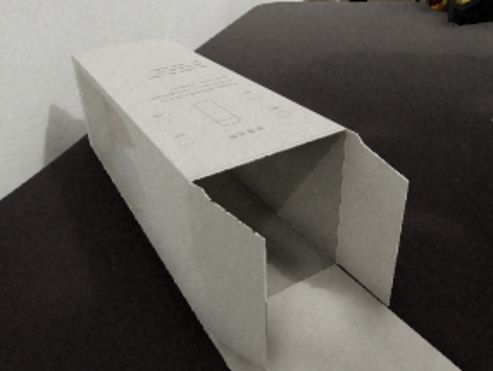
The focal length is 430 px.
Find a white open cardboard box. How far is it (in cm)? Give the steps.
Location: (166, 119)
Edge pixels: (181, 293), (389, 164)
Apparent span = sqrt((389 - 181)**2 + (293 - 164)**2) = 245 px
True span ~ 9.1 cm
Depth = focal length * true span / apparent span = 430 * 9.1 / 245 = 16.0 cm
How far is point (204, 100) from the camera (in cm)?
19.0
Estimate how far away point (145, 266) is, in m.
0.195
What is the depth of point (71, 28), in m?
0.320
